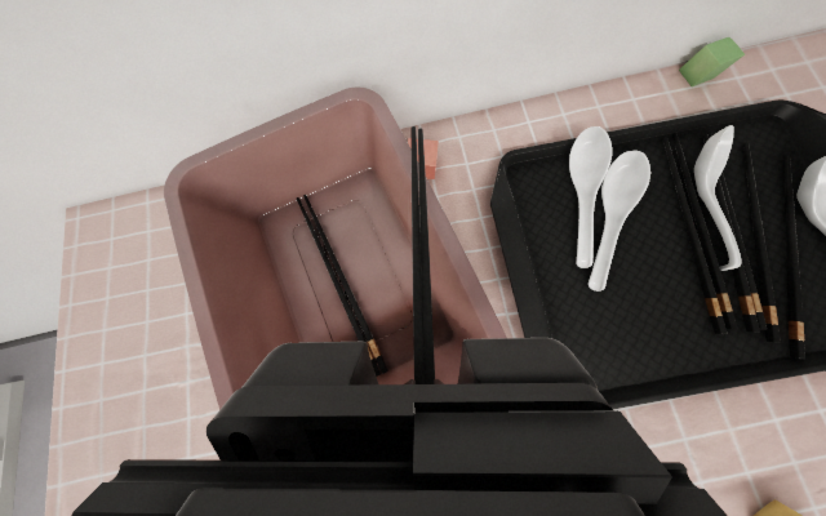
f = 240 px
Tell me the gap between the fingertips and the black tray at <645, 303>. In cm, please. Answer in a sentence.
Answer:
Right now, the black tray at <645, 303> is 28.2 centimetres from the gripper tips.
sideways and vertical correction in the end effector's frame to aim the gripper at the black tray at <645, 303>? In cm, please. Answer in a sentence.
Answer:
The sideways and vertical offset from the gripper's axis to the black tray at <645, 303> is 24.9 centimetres right and 2.0 centimetres down.
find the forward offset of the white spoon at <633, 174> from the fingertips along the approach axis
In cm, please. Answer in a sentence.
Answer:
The axial distance from the jaws to the white spoon at <633, 174> is 19.4 centimetres.
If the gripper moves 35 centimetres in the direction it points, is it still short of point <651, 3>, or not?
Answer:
No
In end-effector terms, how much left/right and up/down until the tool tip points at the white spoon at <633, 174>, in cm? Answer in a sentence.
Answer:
In the plane perpendicular to the gripper's axis, the tool must move to align with the white spoon at <633, 174> by 24.1 centimetres right and 11.3 centimetres up.
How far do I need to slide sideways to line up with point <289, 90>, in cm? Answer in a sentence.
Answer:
Measured left/right from the fingertips, point <289, 90> sits 13.5 centimetres left.
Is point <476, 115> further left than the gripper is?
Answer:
No
